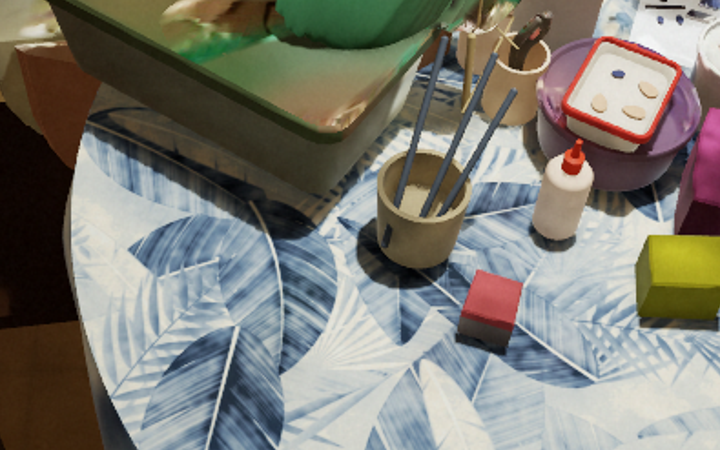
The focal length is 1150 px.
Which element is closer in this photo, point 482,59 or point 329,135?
point 329,135

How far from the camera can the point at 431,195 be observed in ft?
3.800

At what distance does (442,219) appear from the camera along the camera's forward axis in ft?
3.707

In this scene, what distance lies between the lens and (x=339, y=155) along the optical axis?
47.00 inches

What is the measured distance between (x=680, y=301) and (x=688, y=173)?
0.532 feet

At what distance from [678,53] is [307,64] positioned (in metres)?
0.518

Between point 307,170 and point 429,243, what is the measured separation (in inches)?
6.00

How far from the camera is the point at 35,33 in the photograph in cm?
147.8

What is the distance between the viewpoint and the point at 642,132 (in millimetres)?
1204

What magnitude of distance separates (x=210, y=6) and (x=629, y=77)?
45.9 cm

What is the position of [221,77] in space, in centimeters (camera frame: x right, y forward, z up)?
(-13.8, 114.7, 14.7)

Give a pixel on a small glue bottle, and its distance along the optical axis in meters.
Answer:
(560, 204), 1.185 meters

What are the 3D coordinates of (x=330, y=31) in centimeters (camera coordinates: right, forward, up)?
(-3.0, 116.4, 19.6)

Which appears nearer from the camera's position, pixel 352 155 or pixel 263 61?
pixel 263 61

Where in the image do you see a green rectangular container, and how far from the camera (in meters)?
(208,37), 1.179 meters

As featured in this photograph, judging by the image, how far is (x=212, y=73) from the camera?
115.1 centimetres

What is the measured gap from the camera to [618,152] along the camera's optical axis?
121.3 cm

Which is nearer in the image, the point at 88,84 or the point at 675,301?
the point at 675,301

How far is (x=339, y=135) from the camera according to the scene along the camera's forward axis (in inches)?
44.28
